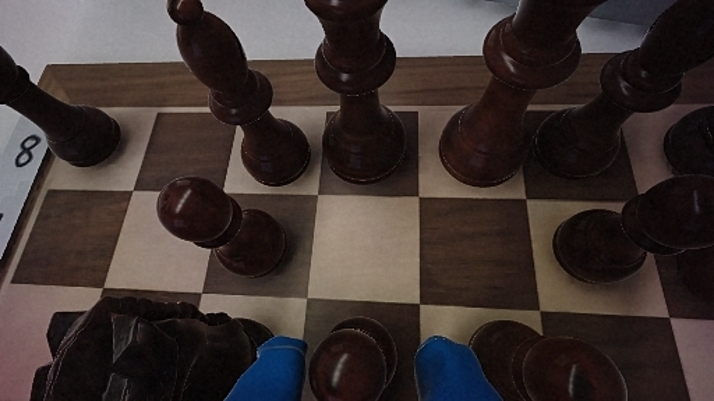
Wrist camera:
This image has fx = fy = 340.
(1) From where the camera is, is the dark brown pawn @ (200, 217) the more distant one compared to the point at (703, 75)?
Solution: Nope.
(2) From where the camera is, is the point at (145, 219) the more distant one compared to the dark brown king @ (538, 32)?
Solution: Yep.
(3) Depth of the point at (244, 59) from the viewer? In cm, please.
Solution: The camera is 9.0 centimeters from the point at (244, 59).
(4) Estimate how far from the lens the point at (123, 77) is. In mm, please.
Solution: Looks like 167 millimeters.
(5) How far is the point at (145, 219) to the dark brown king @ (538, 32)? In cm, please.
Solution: ~14.8 centimeters
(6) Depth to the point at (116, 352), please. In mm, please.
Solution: Looks like 56 millimeters.
